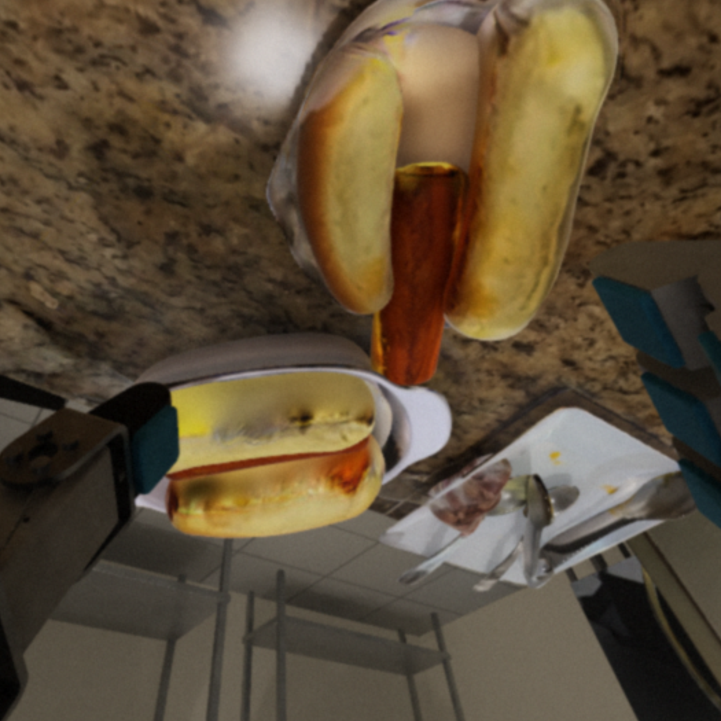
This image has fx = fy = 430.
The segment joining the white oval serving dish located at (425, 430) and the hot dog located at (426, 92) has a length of one hundred ninety-one millimetres.
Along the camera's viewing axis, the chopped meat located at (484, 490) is three hundred eighty-four millimetres out.
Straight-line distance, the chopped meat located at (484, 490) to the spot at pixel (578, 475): one hundred seven millimetres.
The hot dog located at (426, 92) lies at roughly one hundred fifty-five millimetres from the camera.
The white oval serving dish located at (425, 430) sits two hundred eighty-one millimetres from the camera.
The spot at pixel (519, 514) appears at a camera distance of four hundred seventy-two millimetres.
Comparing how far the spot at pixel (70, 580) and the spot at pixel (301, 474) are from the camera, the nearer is the spot at pixel (70, 580).
